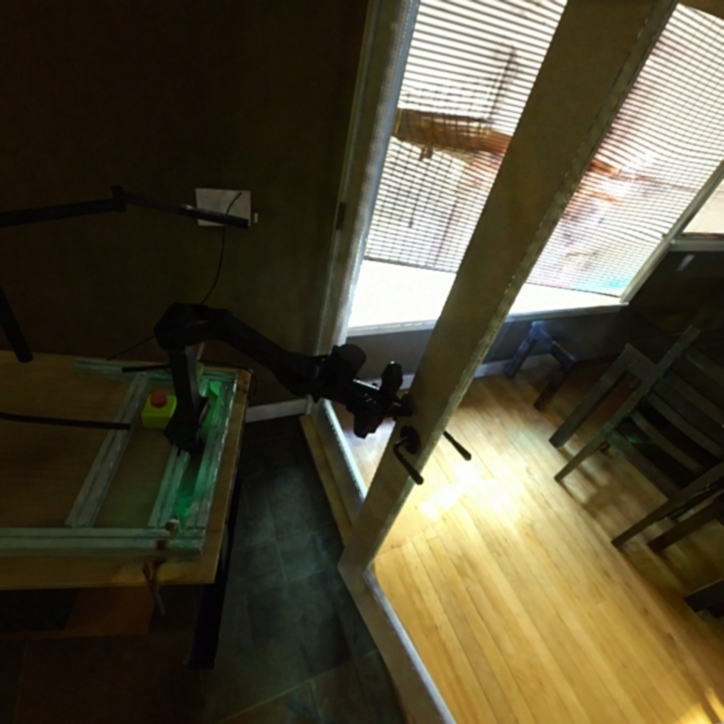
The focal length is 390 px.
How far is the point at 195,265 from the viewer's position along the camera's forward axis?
1344 mm

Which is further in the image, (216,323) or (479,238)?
(216,323)

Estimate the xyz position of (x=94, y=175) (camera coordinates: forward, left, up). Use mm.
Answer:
(1068, 723, 504)

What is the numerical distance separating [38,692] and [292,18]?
198.4cm

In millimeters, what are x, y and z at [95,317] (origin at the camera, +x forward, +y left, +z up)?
(1337, 902, 152)

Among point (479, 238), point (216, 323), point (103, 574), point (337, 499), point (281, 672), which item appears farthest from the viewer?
point (337, 499)

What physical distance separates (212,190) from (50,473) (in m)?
0.867

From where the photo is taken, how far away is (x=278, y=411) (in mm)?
2013

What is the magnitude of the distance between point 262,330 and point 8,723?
4.515ft

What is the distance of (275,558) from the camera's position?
5.048 ft

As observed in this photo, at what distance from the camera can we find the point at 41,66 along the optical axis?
893 millimetres

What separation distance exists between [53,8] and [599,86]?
3.615 ft

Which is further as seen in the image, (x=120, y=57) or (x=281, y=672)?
(x=281, y=672)

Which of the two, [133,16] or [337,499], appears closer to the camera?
[133,16]

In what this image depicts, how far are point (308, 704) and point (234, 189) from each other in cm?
163.1

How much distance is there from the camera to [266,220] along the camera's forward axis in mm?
1328

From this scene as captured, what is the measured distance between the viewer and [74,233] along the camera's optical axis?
1144mm

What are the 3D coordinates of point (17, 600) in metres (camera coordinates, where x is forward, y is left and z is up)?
(1.136, 0.992, -0.685)

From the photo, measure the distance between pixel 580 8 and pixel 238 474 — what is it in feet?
5.866

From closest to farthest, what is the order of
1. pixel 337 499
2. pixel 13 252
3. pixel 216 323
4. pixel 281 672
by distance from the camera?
pixel 216 323 → pixel 13 252 → pixel 281 672 → pixel 337 499

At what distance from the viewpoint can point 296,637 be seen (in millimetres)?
1364

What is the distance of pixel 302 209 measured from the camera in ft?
4.430

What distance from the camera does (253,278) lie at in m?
1.460
